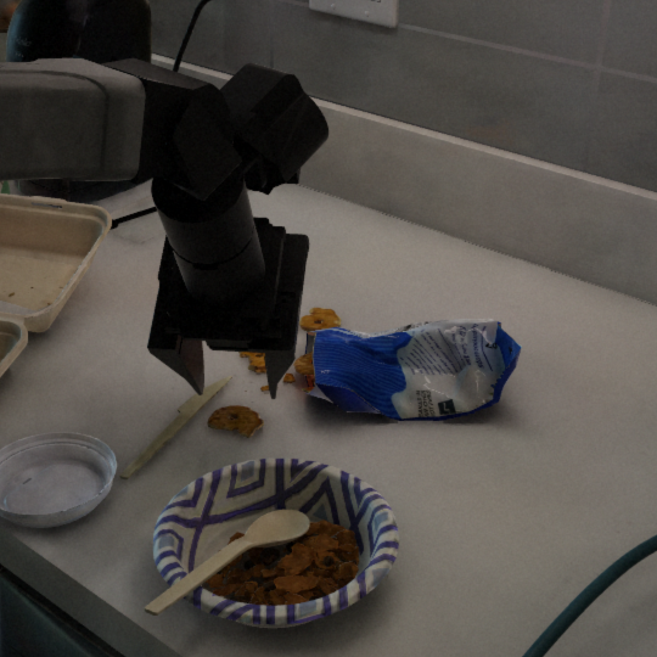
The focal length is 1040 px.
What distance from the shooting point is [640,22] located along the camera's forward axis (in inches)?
35.86

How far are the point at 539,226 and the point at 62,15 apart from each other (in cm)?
53.3

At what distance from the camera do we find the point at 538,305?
3.228 feet

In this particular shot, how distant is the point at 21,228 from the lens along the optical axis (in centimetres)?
100.7

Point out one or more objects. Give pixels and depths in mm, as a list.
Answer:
- blue white snack bag [467, 364]: 824 mm
- loose snack [245, 427]: 799 mm
- small white dish [48, 482]: 742 mm
- cable [544, 641]: 566 mm

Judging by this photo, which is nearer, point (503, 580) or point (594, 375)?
point (503, 580)

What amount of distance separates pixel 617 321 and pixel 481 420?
218mm

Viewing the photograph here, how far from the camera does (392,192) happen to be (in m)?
1.147

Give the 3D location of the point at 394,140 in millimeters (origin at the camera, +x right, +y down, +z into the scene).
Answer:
(71, -202, 1117)

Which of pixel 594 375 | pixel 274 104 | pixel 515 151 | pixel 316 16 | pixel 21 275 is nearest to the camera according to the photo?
pixel 274 104

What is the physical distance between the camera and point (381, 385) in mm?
813

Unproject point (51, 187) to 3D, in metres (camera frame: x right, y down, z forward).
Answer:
(-0.306, -0.155, 1.153)

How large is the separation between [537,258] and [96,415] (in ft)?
1.581

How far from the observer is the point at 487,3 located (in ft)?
3.283

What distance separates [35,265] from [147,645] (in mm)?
466

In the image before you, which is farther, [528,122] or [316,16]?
[316,16]

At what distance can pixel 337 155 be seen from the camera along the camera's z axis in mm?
1178

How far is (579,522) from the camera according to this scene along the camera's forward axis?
716 millimetres
